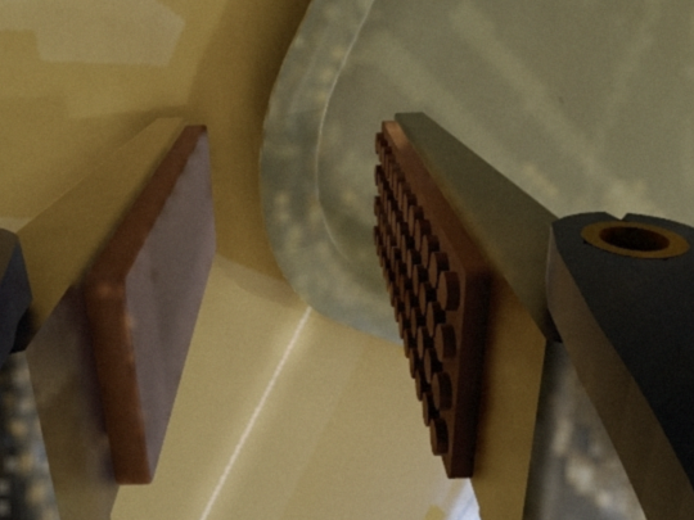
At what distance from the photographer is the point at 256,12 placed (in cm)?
11.3

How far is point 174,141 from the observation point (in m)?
0.087

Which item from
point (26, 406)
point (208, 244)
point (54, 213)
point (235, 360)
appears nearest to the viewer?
point (26, 406)

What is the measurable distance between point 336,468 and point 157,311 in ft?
0.383

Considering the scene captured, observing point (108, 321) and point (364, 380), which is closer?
point (108, 321)

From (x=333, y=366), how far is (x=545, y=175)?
0.258ft

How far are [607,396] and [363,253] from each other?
0.341ft

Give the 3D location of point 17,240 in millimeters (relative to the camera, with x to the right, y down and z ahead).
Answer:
(-21, -1, 42)

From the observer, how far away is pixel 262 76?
118mm

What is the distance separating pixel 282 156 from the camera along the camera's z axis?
0.103 metres

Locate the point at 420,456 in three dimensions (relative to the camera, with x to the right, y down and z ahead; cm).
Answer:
(2.0, 5.5, 19.2)

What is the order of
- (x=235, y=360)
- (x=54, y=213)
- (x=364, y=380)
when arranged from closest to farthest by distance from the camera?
(x=54, y=213) → (x=235, y=360) → (x=364, y=380)

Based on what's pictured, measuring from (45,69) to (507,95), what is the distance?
0.351 feet

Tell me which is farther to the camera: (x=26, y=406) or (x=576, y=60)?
(x=576, y=60)

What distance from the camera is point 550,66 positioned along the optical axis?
17.0 cm

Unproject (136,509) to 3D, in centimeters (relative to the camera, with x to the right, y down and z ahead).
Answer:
(-4.1, 4.8, 13.0)

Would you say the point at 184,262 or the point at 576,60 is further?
the point at 576,60

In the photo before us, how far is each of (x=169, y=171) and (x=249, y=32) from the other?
0.156 feet

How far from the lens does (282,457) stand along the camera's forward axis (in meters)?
0.153

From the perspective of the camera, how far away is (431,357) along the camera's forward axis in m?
0.061

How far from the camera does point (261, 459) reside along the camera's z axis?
0.149 metres

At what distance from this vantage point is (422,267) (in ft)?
0.220

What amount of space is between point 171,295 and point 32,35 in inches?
1.92
